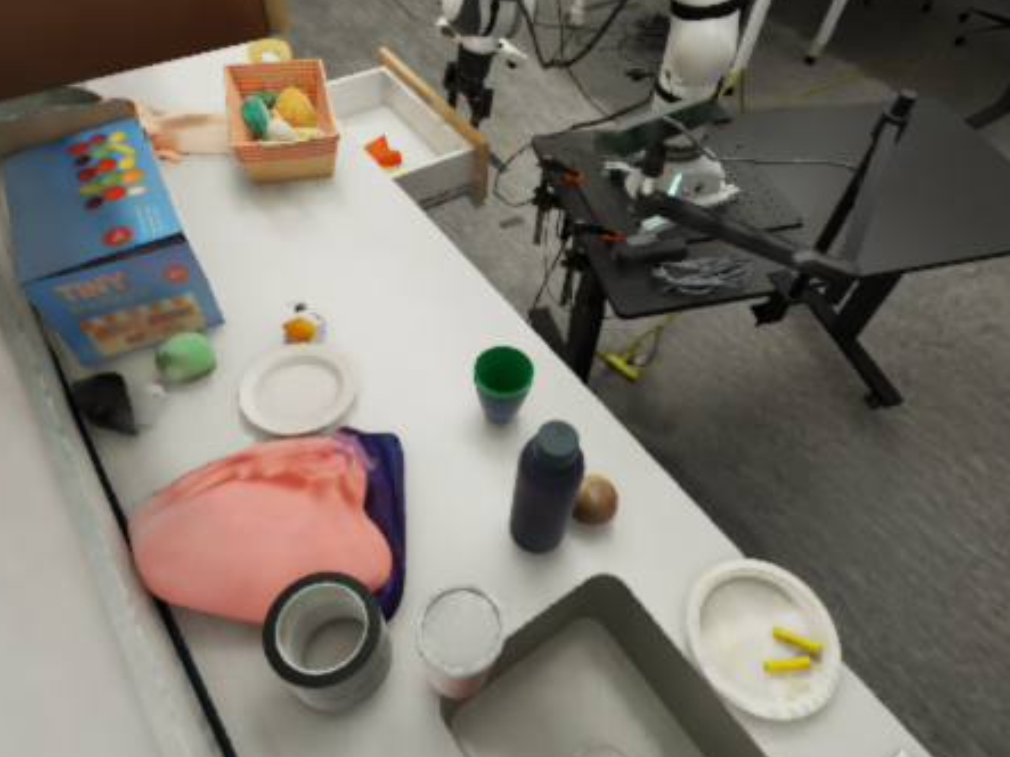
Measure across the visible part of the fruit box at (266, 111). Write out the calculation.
Actual span ≈ 18.2 cm
Edge pixels: (228, 116), (330, 104)
Apparent span = √((330 − 228)² + (116 − 104)²) = 103 px
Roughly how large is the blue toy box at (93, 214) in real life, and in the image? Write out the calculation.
Actual span ≈ 36.3 cm
Edge pixels: (61, 109), (136, 350)
Apparent span = √((136 − 61)² + (350 − 109)²) = 252 px
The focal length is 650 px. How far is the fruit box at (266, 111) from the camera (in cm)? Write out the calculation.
Depth = focal length × actual span ÷ apparent span = 650 × 18.2 ÷ 103 = 114.9 cm
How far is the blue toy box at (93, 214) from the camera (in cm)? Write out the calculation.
Depth = focal length × actual span ÷ apparent span = 650 × 36.3 ÷ 252 = 93.6 cm
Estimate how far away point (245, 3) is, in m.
0.510
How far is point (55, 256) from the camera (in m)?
0.813
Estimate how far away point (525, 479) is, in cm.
68.1
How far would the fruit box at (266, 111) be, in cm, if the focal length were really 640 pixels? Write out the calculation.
Depth = focal length × actual span ÷ apparent span = 640 × 18.2 ÷ 103 = 113.1 cm
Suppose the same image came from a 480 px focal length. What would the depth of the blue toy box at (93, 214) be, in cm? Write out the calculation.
Depth = focal length × actual span ÷ apparent span = 480 × 36.3 ÷ 252 = 69.1 cm
